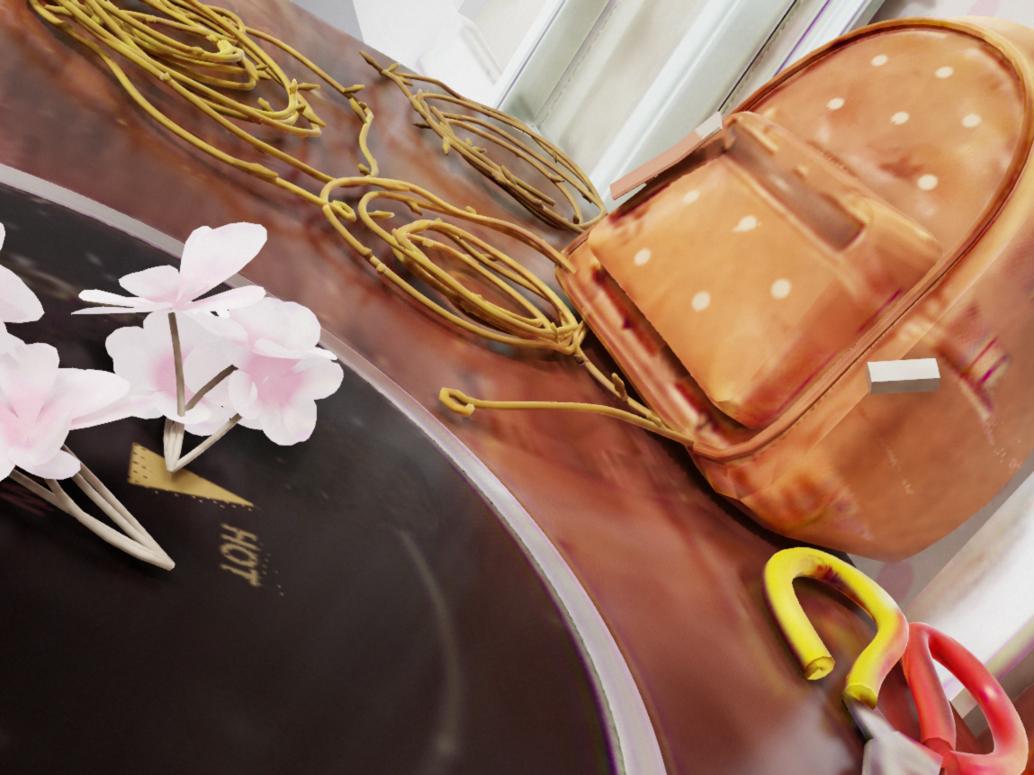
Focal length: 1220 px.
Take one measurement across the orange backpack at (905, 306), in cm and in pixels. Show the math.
Real span: about 20.2 cm
Opposite edges: (758, 89), (1017, 470)
Span in the image = sqrt((1017 - 758)^2 + (470 - 89)^2) = 461 px
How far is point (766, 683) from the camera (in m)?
0.38
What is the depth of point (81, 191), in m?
0.39
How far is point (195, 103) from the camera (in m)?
0.47
